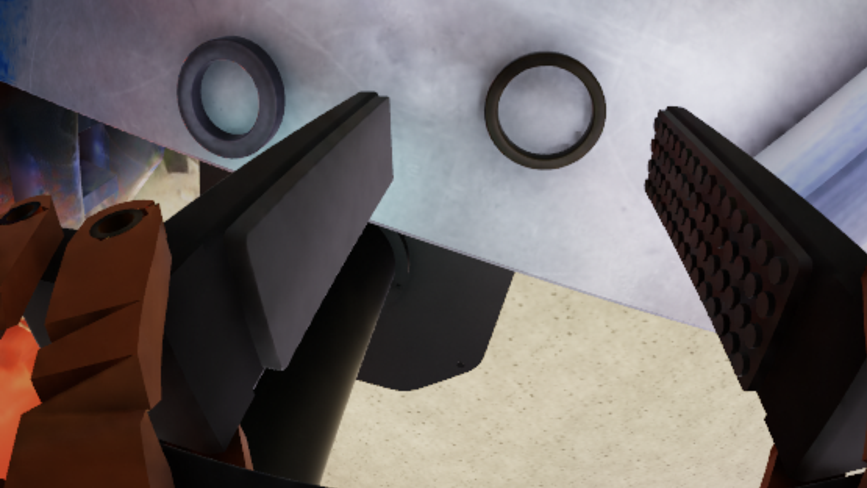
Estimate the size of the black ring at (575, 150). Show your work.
Actual size ≈ 3.6 cm
Edge pixels: (484, 111), (605, 111)
Apparent size = 605 - 484 = 121 px
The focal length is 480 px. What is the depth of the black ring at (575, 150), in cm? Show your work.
Depth = focal length × actual size / apparent size = 480 × 3.6 / 121 = 14.3 cm
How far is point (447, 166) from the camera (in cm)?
15.2
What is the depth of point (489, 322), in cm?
68.1
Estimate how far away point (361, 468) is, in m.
1.539
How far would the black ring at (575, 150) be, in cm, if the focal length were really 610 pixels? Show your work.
Depth = focal length × actual size / apparent size = 610 × 3.6 / 121 = 18.1 cm
